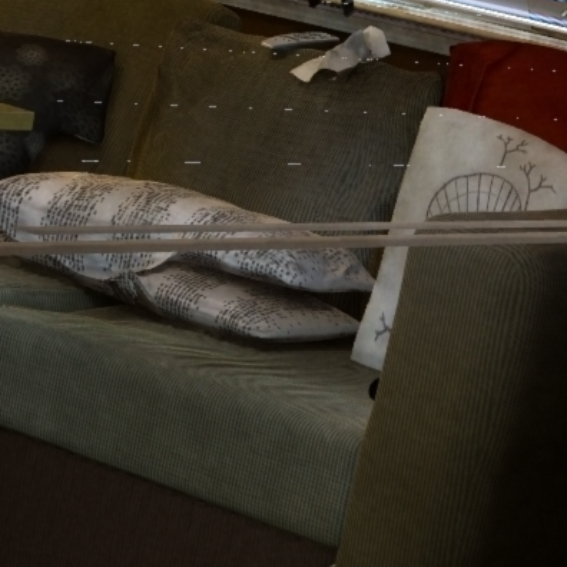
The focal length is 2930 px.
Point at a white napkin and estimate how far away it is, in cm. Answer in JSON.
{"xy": [361, 43], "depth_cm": 471.0}
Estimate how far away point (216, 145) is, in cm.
470.0
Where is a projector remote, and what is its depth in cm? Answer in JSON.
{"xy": [311, 37], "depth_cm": 482.1}
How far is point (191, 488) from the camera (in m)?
3.929
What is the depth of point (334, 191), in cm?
459.5
